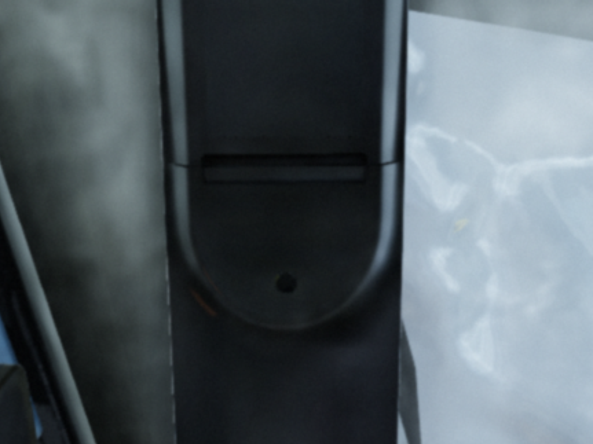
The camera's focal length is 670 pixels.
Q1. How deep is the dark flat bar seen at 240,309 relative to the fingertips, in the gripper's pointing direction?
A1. around 2.1 inches

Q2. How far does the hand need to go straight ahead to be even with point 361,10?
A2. around 2.3 inches

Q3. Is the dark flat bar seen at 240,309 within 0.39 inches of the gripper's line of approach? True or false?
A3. false

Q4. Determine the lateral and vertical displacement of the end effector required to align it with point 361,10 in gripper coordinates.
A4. right 0.1 inches, then up 1.7 inches

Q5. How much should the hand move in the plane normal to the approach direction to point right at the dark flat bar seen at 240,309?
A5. left 0.8 inches, then down 0.5 inches

